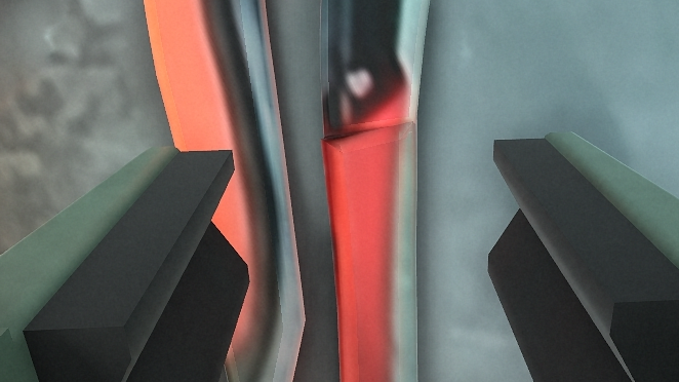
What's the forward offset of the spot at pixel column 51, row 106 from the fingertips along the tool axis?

~34 millimetres

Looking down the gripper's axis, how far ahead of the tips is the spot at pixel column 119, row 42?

~37 millimetres

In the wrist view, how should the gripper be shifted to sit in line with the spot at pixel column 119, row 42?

left: 45 millimetres, then up: 20 millimetres

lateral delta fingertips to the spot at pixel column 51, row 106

left: 58 millimetres

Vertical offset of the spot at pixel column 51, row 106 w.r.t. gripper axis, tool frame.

up: 10 millimetres

